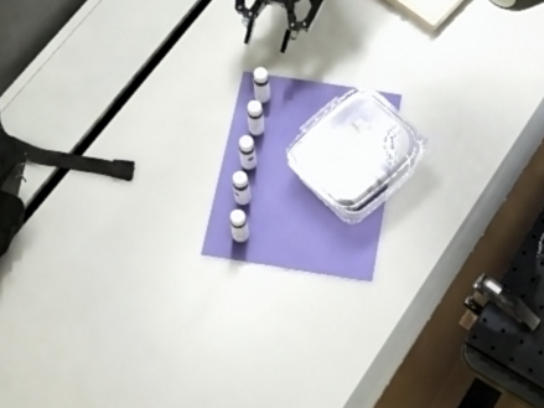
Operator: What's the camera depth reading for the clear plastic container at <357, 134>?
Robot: 155 cm.
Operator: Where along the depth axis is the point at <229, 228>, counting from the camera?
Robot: 156 cm.
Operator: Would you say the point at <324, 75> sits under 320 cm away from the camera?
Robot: Yes.
